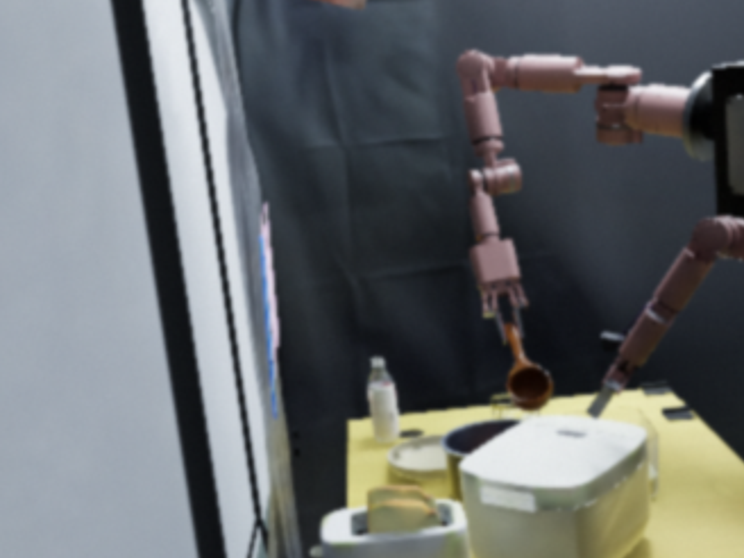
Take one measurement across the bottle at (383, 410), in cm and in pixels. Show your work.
True size ≈ 19.2 cm
Edges: (376, 358), (388, 442)
Apparent size = sqrt((388 - 376)^2 + (442 - 358)^2) = 85 px
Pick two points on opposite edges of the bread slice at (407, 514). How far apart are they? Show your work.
True size ≈ 10.3 cm
Edges: (368, 518), (437, 511)
Apparent size = sqrt((437 - 368)^2 + (518 - 511)^2) = 69 px
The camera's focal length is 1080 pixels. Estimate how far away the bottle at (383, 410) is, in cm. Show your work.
Depth = focal length * true size / apparent size = 1080 * 19.2 / 85 = 244.0 cm
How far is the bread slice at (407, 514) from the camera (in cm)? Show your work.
Depth = focal length * true size / apparent size = 1080 * 10.3 / 69 = 161.2 cm
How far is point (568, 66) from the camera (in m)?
2.20
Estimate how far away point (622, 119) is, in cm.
217.3
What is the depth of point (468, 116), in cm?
225.5
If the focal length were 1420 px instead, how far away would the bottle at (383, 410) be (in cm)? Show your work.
Depth = focal length * true size / apparent size = 1420 * 19.2 / 85 = 320.8 cm
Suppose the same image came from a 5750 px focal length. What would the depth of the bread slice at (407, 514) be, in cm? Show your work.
Depth = focal length * true size / apparent size = 5750 * 10.3 / 69 = 858.3 cm
